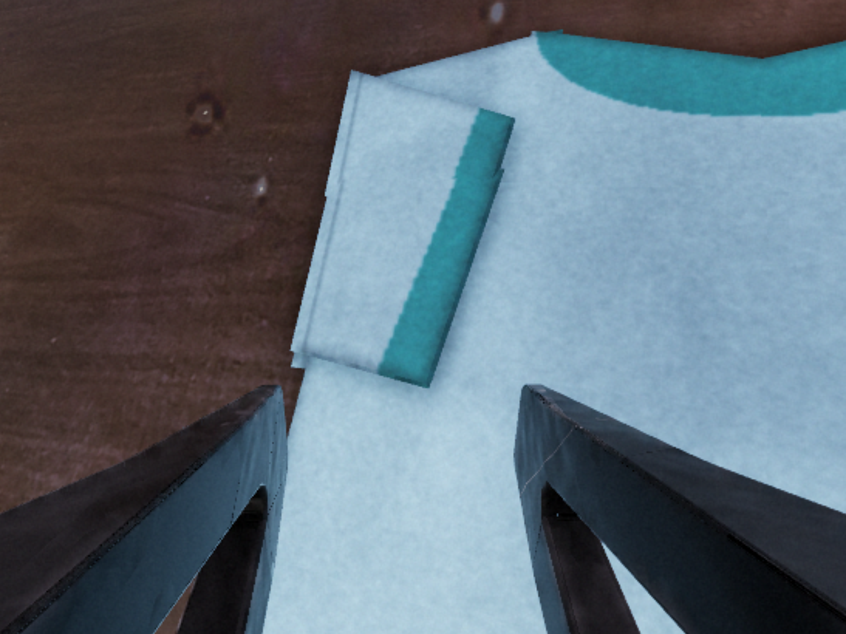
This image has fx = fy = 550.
The spot at pixel [822, 3]: lateral and vertical shift needed to align the TCP (millimetres)? Digits only. Count right and down as positive. Answer: 151, -65
How distant is the spot at pixel [483, 427] from the gripper fingertips (millimetres)? Digits only. Answer: 96
Say how far the tool tip is from the spot at pixel [81, 280]. Give it in millimetres. Digits only. Answer: 216
How far forward, along the gripper's axis, is the spot at pixel [822, 3] from the tips of the jaws (millimetres)? Digits only. Answer: 151
